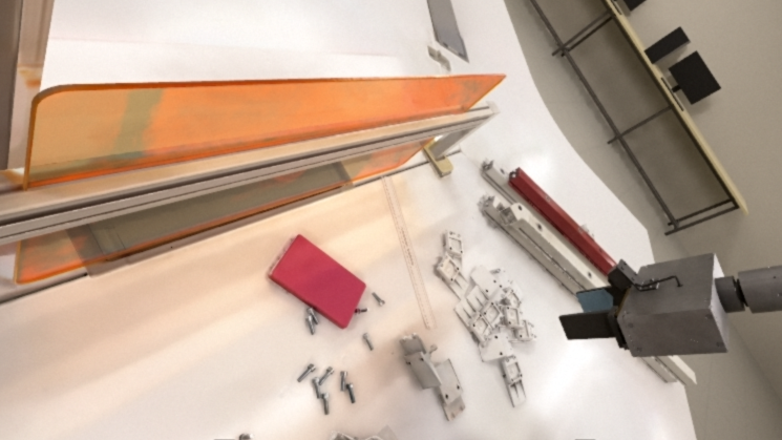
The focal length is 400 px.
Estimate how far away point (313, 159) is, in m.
0.474
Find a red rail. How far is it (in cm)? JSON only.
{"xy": [571, 232], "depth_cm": 114.7}
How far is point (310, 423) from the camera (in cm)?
51.0
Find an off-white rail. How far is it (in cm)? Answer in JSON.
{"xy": [570, 268], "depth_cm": 103.5}
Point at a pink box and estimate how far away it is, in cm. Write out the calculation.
Position in the image: (309, 265)
Edges: (282, 254), (356, 307)
Span in pixels = √((356 - 282)² + (307 - 254)²) = 91 px
True span ≈ 13.7 cm
Depth = focal length × true span / span in pixels = 400 × 13.7 / 91 = 60.2 cm
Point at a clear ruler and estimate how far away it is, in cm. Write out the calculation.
Position in the image: (399, 216)
Edges: (385, 176), (431, 329)
Span in pixels = √((431 - 385)² + (329 - 176)²) = 160 px
True span ≈ 30.6 cm
Depth = focal length × true span / span in pixels = 400 × 30.6 / 160 = 76.5 cm
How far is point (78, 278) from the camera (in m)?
0.420
